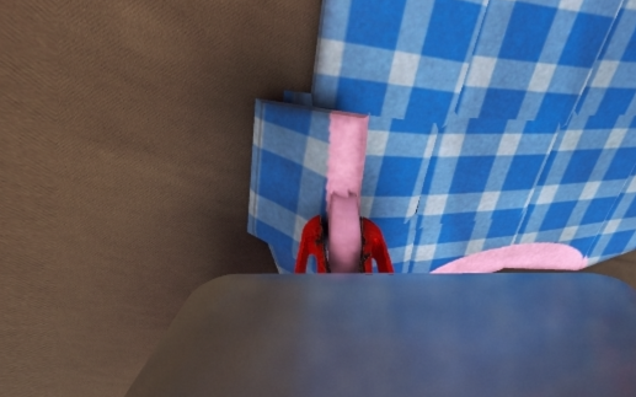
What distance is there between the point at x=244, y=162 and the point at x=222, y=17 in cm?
6.5 cm

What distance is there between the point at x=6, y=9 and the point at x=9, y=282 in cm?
13.1 cm

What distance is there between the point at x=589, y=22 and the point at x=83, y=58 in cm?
24.6 cm

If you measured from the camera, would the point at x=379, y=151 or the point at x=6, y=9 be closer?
The point at x=6, y=9

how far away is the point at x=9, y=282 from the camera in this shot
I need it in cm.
16.6 cm

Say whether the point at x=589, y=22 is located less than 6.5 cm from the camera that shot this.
No

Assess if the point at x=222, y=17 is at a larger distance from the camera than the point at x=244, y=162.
No

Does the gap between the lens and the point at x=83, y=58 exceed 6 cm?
Yes

